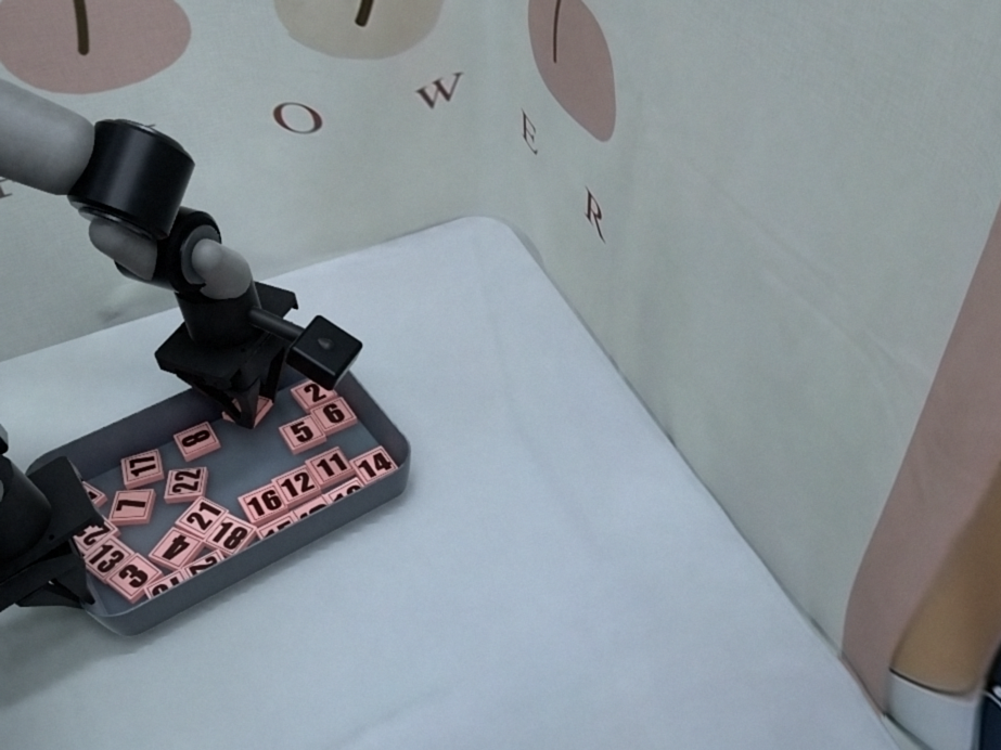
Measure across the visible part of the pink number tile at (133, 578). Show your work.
Real size ≈ 3.1 cm
Endpoints: (118, 592), (150, 563)
Size in pixels = sqrt((150 - 118)^2 + (592 - 563)^2) = 43 px
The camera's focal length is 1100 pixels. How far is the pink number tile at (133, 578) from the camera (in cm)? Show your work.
Depth = focal length * real size / size in pixels = 1100 * 3.1 / 43 = 79.3 cm
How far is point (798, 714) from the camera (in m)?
0.74
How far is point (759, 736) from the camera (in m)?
0.73
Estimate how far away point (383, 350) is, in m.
1.00
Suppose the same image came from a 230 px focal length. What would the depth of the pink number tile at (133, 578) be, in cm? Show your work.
Depth = focal length * real size / size in pixels = 230 * 3.1 / 43 = 16.6 cm
